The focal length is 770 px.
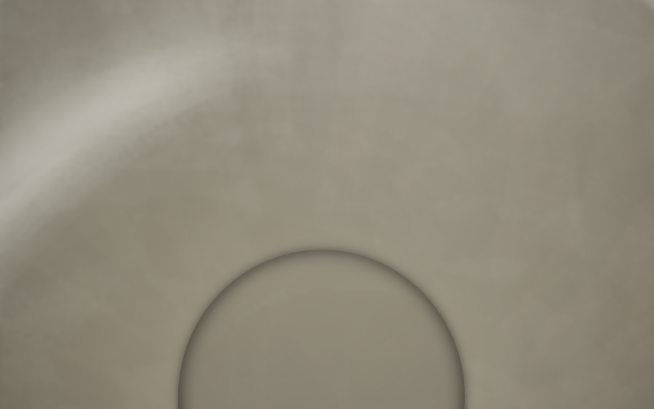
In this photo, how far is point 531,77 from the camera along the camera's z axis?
7.9cm

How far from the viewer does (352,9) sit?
83 mm

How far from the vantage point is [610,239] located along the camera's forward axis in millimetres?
81

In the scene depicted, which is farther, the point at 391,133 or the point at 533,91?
the point at 391,133

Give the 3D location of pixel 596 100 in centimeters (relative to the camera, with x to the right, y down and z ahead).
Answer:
(2.6, -1.0, 7.4)

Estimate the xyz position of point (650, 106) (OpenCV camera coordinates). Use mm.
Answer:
(29, -9, 68)

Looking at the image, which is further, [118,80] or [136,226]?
[136,226]

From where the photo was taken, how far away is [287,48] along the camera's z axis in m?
0.089

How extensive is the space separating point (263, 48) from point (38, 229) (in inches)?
1.27

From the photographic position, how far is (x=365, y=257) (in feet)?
0.483

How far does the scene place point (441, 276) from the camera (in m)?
0.133

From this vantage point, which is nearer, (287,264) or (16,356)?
(16,356)

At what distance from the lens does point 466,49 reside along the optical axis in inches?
3.25

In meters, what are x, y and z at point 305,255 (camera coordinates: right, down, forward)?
(-0.004, 0.010, 0.147)

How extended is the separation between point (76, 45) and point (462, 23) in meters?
0.039

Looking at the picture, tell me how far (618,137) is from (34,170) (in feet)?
0.193

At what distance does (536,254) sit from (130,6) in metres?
0.058

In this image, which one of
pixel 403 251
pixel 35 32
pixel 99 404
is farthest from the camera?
pixel 403 251

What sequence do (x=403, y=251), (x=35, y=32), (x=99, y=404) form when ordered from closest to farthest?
(x=35, y=32)
(x=99, y=404)
(x=403, y=251)

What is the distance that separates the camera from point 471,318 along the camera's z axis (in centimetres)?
12.9

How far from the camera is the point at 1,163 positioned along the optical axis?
0.245 ft

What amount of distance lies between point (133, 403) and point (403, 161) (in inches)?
2.14
